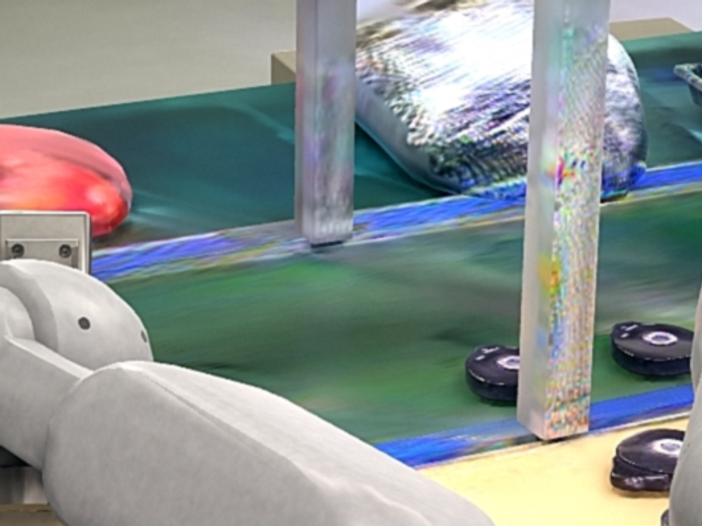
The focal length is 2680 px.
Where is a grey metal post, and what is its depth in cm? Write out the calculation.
Location: (563, 45)
Opposite edges: (525, 217), (598, 221)
Apparent size = √((598 − 525)² + (221 − 217)²) = 73 px
True size ≈ 5.1 cm
Distance from the camera = focal length × true size / apparent size = 2680 × 5.1 / 73 = 187.2 cm
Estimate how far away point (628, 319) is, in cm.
206.6
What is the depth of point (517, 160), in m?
2.29
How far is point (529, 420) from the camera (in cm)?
184.2
